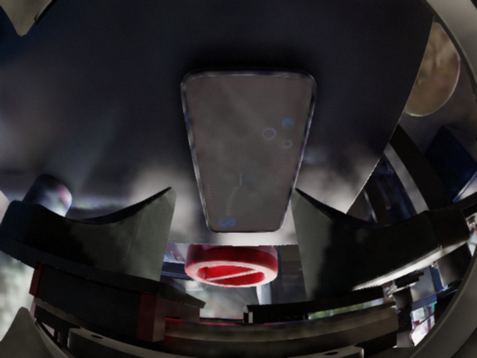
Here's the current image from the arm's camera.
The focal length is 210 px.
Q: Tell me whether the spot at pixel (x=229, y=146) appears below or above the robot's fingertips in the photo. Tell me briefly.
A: The spot at pixel (x=229, y=146) appears above the robot's fingertips in the photo.
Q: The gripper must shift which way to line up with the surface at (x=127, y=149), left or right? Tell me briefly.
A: Left, I think.
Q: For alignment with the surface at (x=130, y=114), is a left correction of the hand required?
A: yes
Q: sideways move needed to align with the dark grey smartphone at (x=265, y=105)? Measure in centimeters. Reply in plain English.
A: 2.0 cm right to line up with the dark grey smartphone.
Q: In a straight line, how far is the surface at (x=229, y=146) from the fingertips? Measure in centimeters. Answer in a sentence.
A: I'd put it at 2.7 cm.
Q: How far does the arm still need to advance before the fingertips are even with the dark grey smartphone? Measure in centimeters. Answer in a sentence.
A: I'd say 2.0 cm.
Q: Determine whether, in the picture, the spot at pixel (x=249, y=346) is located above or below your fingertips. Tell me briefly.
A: The spot at pixel (x=249, y=346) appears below the fingertips in the picture.
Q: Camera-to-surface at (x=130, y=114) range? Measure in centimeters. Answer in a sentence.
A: It's roughly 12.6 cm from the lens.
